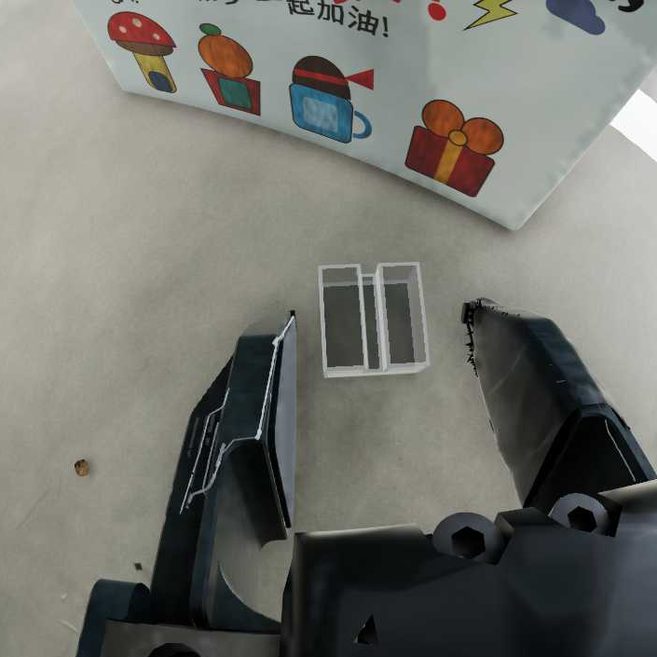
[INFO] the spot at pixel (x=69, y=345) left/right of gripper: left
[INFO] fingertip-to-spot at pixel (x=395, y=204) distance: 4.9 cm
[INFO] remaining stroke from fingertips to the spot at pixel (x=140, y=20): 5.6 cm
[INFO] side shift to align with the spot at pixel (x=140, y=20): 7.2 cm left
